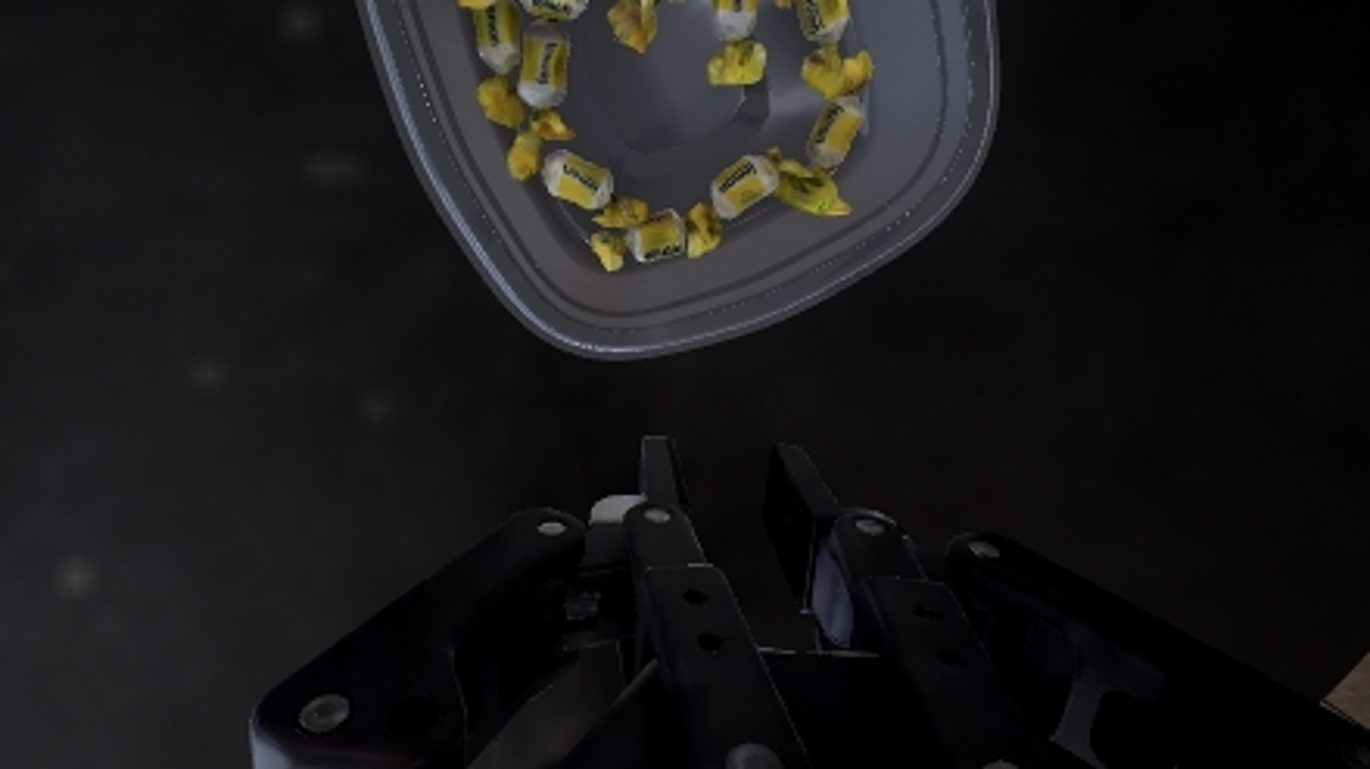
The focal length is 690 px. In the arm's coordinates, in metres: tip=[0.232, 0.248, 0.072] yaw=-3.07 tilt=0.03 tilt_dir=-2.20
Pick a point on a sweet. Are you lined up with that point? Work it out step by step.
Sweet: pixel (733, 23)
Going straight down, the gripper lands at: (672, 357)
Error right in the image ≈ 0.009 m
Error up in the image ≈ 0.122 m
Image right, in the arm's axes = (cos(yaw), sin(yaw)) = (cos(-3.07), sin(-3.07)) = (-0.997, -0.072)
Image up, in the arm's axes = (-sin(yaw), cos(yaw)) = (0.072, -0.997)
Move = error right · image right + error up · image up = 0.009 · (-0.997, -0.072) + 0.122 · (0.072, -0.997) = (0.000, -0.122) m
New position = tip + move = (0.232, 0.248) + (0.000, -0.122) = (0.232, 0.126) m
Distance to move = √(0.000² + (-0.122)²) = 0.122 m
Lined up (within 0.02 m)? 0.122 ≥ 0.02, so no
